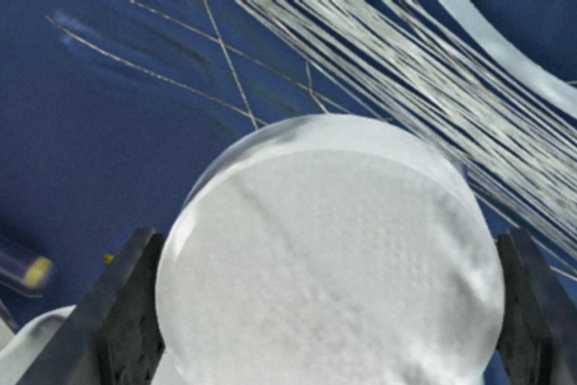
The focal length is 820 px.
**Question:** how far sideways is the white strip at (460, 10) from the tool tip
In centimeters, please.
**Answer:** right 4.4

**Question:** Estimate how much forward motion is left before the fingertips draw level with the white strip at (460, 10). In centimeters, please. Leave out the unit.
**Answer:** 14.8

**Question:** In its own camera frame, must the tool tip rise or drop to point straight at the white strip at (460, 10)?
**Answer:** up

